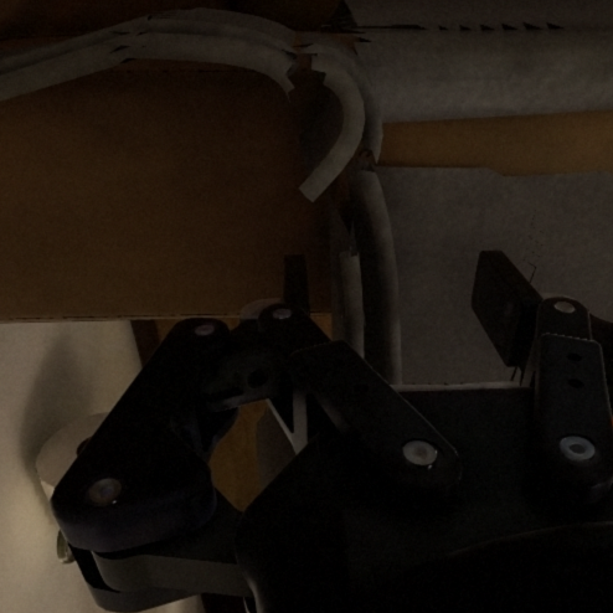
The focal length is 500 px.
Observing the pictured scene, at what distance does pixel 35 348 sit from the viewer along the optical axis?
1.812 ft

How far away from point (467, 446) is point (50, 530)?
1.949 ft

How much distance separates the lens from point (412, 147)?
0.593 feet

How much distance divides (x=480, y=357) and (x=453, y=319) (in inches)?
0.90

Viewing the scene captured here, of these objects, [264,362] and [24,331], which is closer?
[264,362]

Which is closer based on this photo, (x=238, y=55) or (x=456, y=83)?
(x=238, y=55)

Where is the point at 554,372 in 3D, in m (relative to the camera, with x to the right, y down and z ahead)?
(0.048, 0.013, 0.095)

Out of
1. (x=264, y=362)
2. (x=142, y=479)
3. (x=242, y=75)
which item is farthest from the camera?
(x=242, y=75)

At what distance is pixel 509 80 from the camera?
168 mm

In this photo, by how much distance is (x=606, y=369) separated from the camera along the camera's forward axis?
12.3 centimetres

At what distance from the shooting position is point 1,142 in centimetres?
17.8

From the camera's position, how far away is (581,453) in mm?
77

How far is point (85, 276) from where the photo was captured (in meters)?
0.202

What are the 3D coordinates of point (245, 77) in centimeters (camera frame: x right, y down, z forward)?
(-2.0, -7.4, 17.1)

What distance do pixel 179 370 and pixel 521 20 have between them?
0.165 m

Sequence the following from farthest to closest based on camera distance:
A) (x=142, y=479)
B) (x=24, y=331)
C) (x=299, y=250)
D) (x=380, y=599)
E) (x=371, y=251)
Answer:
(x=24, y=331), (x=299, y=250), (x=371, y=251), (x=142, y=479), (x=380, y=599)

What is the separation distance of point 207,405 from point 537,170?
0.480 ft

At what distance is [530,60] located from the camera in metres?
0.167

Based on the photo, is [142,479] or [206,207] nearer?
[142,479]

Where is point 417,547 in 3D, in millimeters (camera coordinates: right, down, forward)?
(16, 35, 70)

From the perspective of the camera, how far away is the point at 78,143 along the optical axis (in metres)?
0.179

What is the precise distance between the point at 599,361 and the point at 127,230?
16.2 centimetres

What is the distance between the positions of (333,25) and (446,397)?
242mm
